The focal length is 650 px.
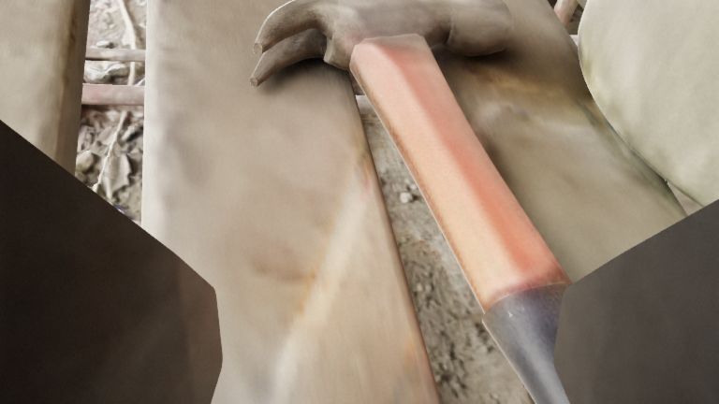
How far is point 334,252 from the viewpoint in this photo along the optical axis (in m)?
0.175

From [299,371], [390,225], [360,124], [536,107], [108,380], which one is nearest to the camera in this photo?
[108,380]

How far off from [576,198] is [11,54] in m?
0.191

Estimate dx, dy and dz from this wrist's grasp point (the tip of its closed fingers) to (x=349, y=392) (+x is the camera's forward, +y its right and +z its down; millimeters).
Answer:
(66, -6, 28)

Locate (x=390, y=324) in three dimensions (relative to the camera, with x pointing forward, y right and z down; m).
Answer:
(0.163, 0.008, 0.031)

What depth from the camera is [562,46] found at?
266 millimetres

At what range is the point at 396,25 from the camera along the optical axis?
218mm

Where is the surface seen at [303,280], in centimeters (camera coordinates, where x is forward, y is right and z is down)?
(16.7, -1.4, 2.0)

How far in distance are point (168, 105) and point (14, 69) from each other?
2.20 inches

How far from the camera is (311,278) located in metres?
0.168

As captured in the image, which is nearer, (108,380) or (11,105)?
(108,380)

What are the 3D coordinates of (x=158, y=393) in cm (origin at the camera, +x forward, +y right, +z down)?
(6.0, -1.9, 1.8)

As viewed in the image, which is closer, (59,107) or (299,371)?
(299,371)

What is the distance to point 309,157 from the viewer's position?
7.72 inches

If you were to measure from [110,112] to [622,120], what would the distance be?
139.1cm

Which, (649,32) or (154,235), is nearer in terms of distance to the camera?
(154,235)

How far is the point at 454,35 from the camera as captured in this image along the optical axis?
0.235m

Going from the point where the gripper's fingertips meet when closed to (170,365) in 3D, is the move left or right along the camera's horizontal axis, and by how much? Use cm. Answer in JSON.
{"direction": "left", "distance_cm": 2.2}

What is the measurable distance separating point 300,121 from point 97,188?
1194mm

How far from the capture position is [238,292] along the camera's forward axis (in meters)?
0.162

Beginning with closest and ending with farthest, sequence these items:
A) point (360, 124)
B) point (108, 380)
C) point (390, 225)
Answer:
point (108, 380)
point (390, 225)
point (360, 124)

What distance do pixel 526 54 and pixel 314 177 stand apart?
116 mm

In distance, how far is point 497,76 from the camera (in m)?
0.245

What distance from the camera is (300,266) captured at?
170 millimetres

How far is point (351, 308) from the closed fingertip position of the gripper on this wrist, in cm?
8.2

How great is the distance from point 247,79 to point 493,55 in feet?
0.326

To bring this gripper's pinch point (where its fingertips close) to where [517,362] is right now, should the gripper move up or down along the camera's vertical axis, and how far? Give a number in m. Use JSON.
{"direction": "down", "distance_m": 0.022}
